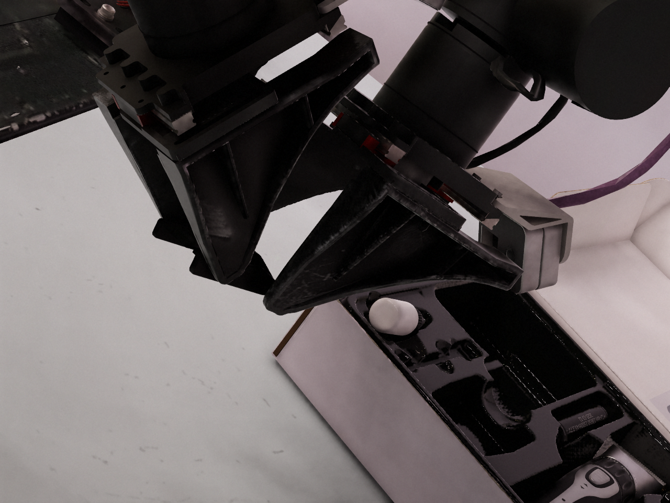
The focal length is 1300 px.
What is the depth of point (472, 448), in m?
0.697
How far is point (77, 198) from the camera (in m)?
0.772
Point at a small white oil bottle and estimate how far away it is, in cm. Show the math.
Location: (391, 309)
Edge pixels: (390, 333), (397, 299)
Size in the image = sqrt((397 - 390)^2 + (333 - 299)^2) = 35 px
Actual size ≈ 2.0 cm
Distance from the camera = focal length * actual size / size in the image = 1300 * 2.0 / 35 = 74.3 cm
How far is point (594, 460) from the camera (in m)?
0.789
